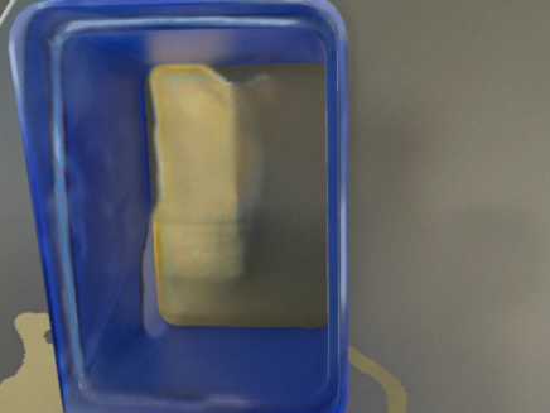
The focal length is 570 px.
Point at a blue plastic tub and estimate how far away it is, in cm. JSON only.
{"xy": [71, 116], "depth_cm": 20.6}
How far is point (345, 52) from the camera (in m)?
0.173
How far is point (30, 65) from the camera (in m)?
0.189
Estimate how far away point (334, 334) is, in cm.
20.3
